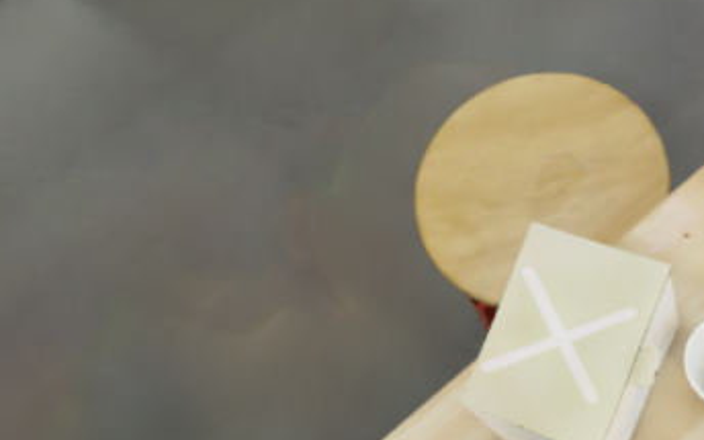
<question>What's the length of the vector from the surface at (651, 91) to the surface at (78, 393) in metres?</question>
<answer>Roughly 1.30 metres in a straight line.</answer>
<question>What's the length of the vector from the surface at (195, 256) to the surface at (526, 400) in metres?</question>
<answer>Roughly 1.57 metres in a straight line.</answer>
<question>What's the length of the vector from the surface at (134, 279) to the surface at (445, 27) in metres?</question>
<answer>Roughly 0.84 metres in a straight line.</answer>
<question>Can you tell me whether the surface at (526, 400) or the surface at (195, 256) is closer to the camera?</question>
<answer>Looks like the surface at (526, 400).</answer>
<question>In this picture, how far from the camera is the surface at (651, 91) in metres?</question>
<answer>The surface at (651, 91) sits about 2.09 metres away.</answer>
